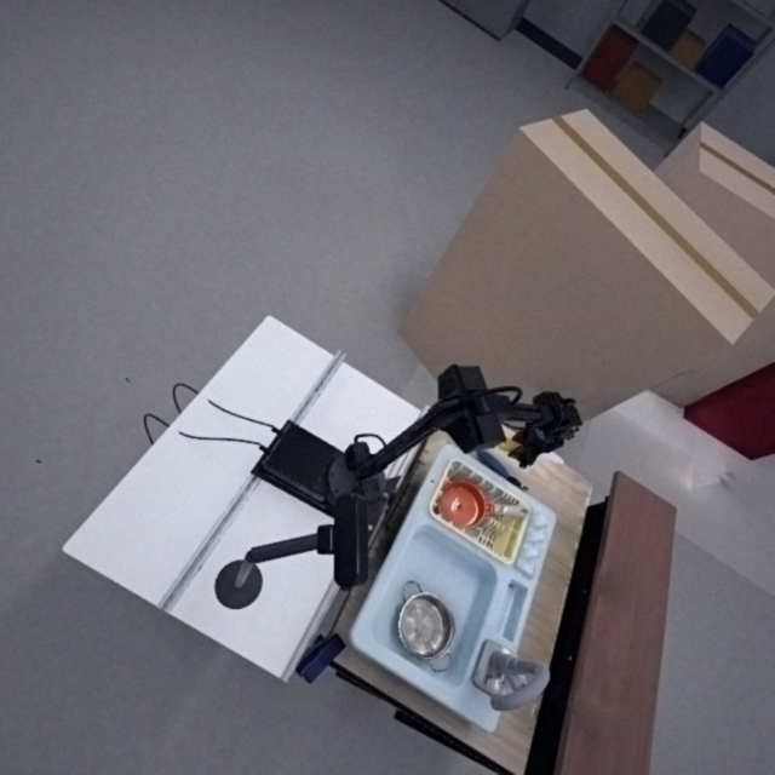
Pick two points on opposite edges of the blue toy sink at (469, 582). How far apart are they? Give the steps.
Actual size ~ 38.9 cm
Edges: (418, 688), (516, 486)
Size in pixels = sqrt((516 - 418)**2 + (688 - 486)**2) = 225 px
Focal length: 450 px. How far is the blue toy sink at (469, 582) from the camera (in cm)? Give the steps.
Distance = focal length * actual size / size in pixels = 450 * 38.9 / 225 = 77.8 cm
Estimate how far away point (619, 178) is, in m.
1.257
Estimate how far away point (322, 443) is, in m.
0.807
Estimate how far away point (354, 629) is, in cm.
69.4
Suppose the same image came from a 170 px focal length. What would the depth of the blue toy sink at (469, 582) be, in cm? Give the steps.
Distance = focal length * actual size / size in pixels = 170 * 38.9 / 225 = 29.4 cm
